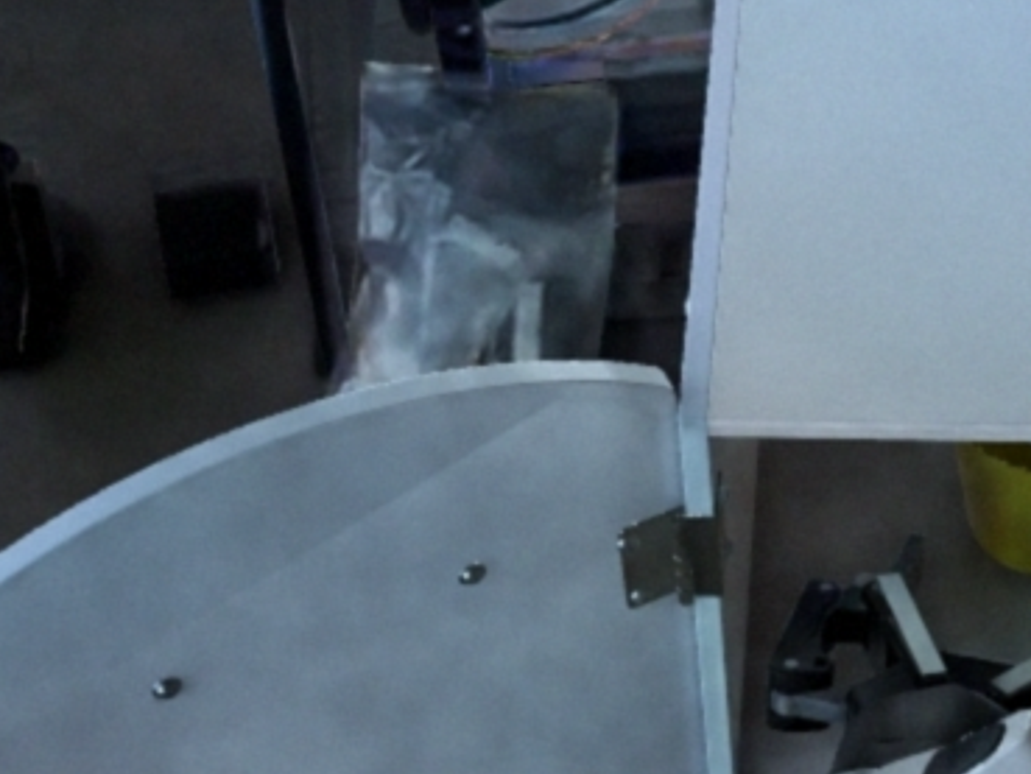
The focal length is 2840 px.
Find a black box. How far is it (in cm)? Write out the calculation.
Location: (266, 252)
Endpoints: (159, 248), (270, 229)
Size in the image = sqrt((270 - 159)^2 + (248 - 229)^2) = 113 px
Actual size ≈ 11.5 cm
Distance = focal length * actual size / size in the image = 2840 * 11.5 / 113 = 289.0 cm
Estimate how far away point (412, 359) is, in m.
2.865
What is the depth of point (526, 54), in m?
2.766
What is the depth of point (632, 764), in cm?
102.0
